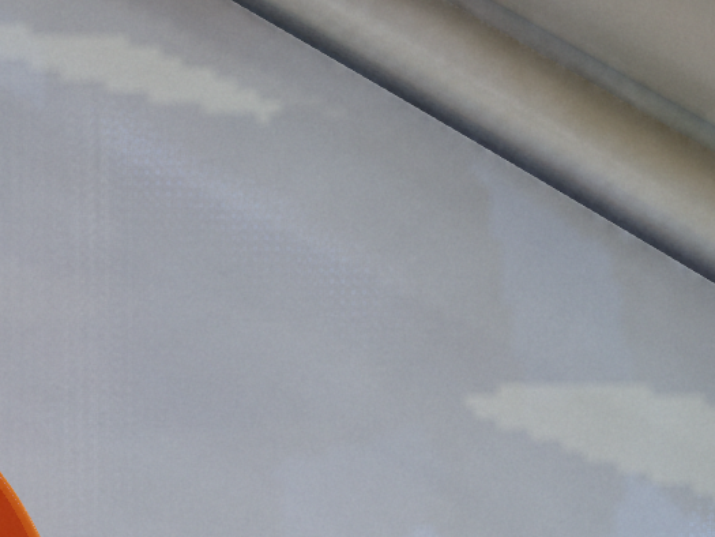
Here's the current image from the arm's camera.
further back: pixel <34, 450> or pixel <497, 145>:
Pixel <497, 145>
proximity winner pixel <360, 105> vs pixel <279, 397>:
Pixel <279, 397>
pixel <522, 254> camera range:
303 mm
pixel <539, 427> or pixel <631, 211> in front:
Pixel <539, 427>
